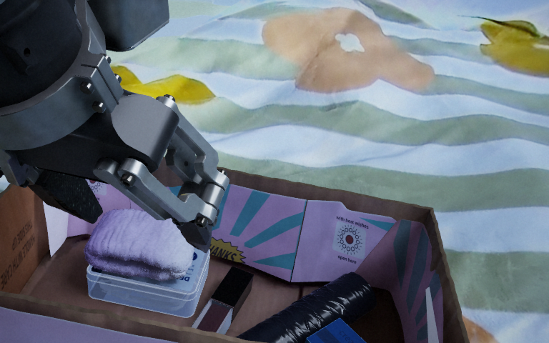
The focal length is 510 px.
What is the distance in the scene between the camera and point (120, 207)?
0.452 meters

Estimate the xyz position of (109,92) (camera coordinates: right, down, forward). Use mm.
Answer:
(-58, -28, 179)

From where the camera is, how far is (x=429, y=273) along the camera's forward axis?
38.7 centimetres

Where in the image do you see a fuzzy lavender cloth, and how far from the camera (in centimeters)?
(119, 234), 39.0 centimeters

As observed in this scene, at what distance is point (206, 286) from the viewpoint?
436mm

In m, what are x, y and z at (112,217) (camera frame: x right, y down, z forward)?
(-0.129, 0.037, 0.407)

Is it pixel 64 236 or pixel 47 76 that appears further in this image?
pixel 64 236

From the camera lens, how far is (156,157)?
195 mm

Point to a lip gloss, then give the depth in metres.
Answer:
(226, 310), 0.392 metres

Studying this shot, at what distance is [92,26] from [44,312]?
0.178 meters

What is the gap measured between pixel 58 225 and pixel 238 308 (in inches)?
6.50

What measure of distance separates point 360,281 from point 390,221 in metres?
0.057

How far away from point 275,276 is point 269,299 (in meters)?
0.025

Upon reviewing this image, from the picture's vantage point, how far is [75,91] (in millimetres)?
172

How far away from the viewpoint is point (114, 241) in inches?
15.10

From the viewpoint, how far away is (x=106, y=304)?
1.326ft

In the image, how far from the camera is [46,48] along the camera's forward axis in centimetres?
15.7

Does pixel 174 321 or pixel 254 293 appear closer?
pixel 174 321

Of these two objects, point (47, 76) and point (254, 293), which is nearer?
point (47, 76)
